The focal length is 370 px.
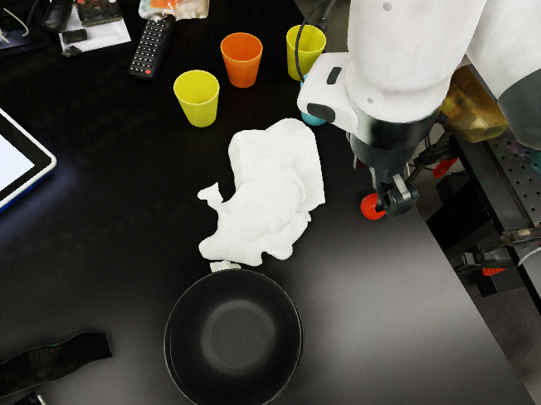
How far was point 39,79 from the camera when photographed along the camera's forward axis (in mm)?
748

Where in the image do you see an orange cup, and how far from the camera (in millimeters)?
[238, 49], 746 millimeters

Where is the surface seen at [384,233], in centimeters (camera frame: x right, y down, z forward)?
(20.3, 5.4, 64.8)

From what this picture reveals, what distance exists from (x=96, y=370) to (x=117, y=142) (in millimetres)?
385

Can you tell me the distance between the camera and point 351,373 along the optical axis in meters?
0.551

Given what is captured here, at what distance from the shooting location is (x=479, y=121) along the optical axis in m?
0.335

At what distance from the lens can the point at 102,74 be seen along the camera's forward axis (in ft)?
2.501

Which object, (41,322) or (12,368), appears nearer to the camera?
(12,368)

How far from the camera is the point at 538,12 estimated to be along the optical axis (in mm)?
215

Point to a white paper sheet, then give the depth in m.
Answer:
[113, 36], 0.804 m

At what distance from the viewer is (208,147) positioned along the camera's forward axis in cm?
70.3

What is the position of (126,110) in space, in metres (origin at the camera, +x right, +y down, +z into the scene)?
(-0.278, -0.179, 0.728)

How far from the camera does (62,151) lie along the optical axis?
2.244 feet

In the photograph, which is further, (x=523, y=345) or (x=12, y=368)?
(x=523, y=345)

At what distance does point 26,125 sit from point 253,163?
1.405 ft

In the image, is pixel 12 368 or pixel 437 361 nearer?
pixel 12 368

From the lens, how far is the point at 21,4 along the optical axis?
0.830 meters

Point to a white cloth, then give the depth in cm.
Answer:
(273, 171), 64.8 cm

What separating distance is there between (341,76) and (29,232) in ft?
1.827

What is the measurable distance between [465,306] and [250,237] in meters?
0.376

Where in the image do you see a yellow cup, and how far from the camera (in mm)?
(192, 84), 693 mm
